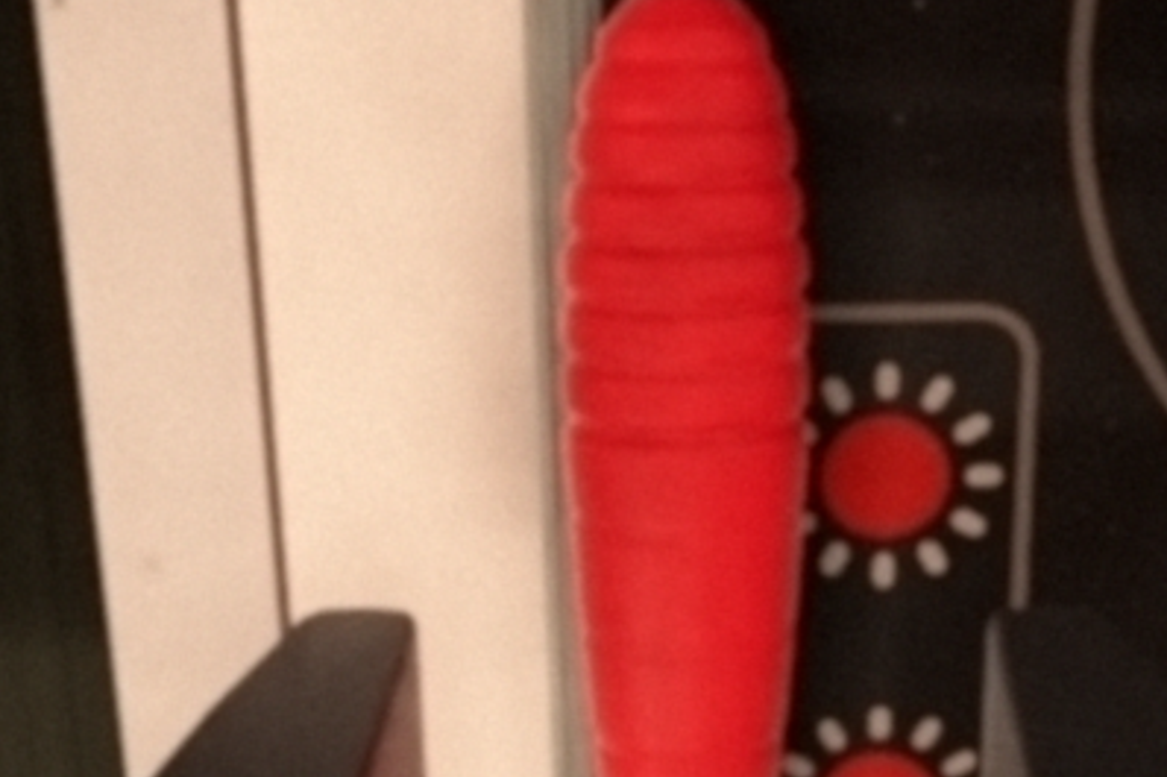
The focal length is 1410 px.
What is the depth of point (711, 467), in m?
0.121
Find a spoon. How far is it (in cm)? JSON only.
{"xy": [655, 253], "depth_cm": 11.7}
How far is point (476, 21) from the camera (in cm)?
13.3
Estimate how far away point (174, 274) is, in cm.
13.7
